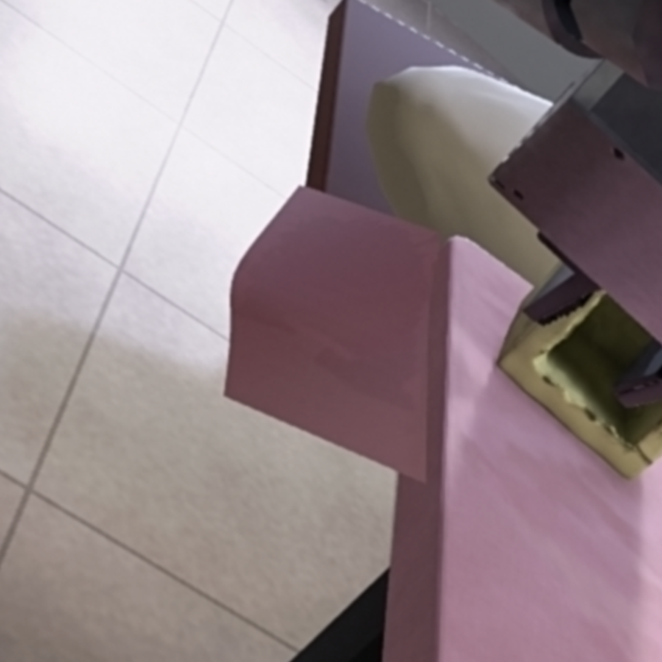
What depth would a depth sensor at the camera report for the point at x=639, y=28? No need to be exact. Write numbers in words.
twenty-eight centimetres
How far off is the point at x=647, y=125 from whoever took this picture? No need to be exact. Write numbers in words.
thirty-seven centimetres
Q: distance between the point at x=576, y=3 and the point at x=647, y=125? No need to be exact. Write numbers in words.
nine centimetres
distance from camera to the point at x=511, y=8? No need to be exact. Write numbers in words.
thirty-one centimetres
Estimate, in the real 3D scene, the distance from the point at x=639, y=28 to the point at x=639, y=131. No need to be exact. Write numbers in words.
ten centimetres
